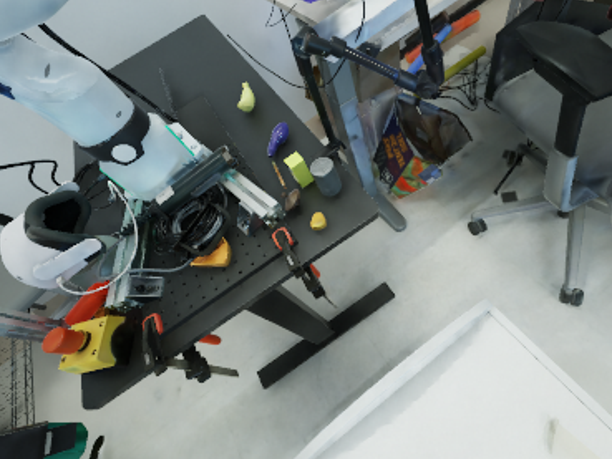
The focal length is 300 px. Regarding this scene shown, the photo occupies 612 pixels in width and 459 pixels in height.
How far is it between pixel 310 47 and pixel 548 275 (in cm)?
110.7

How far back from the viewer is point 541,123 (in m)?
0.714

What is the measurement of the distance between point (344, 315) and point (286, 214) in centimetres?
69.5

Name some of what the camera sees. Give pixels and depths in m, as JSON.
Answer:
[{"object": "yellow emergency button box", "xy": [90, 343], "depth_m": 0.519}, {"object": "white panel", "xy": [430, 347], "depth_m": 0.246}, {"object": "coiled black cable", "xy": [168, 231], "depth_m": 0.620}]

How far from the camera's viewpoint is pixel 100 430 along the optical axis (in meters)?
1.310

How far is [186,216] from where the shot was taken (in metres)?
0.648

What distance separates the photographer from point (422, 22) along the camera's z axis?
366 millimetres

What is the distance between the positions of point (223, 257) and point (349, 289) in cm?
75.6

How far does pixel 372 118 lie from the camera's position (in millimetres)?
1173

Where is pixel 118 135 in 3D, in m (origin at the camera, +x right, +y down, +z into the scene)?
(-0.297, -0.152, 0.530)

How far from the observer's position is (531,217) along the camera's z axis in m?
1.076

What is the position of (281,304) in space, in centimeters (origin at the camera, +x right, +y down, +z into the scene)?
(-5.5, 18.8, 75.2)

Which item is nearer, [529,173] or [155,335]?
[155,335]

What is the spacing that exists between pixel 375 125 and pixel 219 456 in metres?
1.382

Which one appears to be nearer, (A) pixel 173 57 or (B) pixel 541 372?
(B) pixel 541 372

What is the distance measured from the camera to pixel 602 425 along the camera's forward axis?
21.1cm

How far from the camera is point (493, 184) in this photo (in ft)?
3.943

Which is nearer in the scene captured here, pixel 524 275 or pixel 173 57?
pixel 524 275
